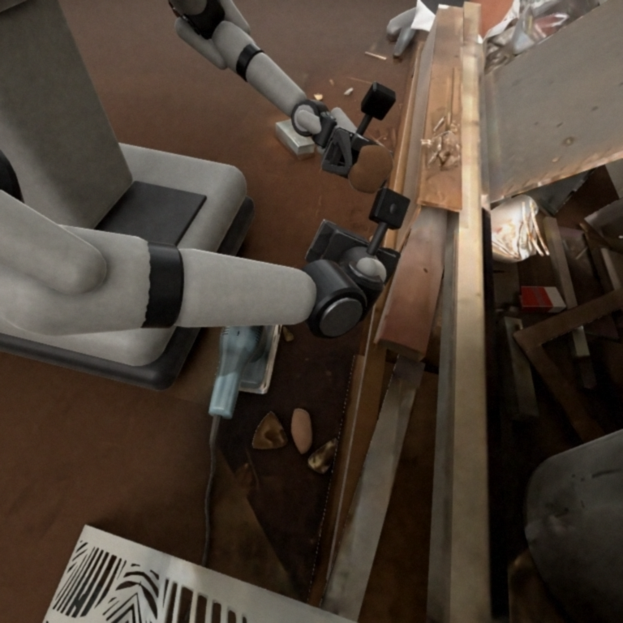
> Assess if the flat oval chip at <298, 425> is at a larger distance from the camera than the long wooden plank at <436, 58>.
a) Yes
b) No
b
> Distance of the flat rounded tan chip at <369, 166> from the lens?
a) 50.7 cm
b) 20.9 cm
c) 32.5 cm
a
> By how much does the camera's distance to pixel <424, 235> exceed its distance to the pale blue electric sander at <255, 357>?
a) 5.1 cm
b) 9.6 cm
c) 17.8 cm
b
